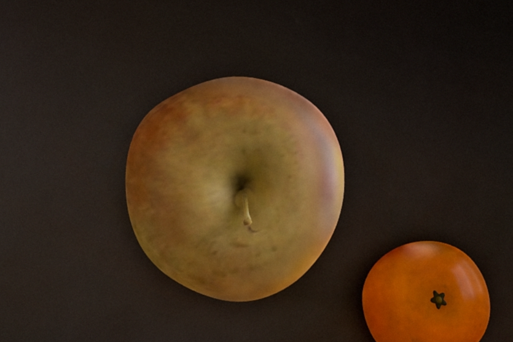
1. How wide must the gripper open to fit around the apple? I need it in centimetres.
7.0cm.
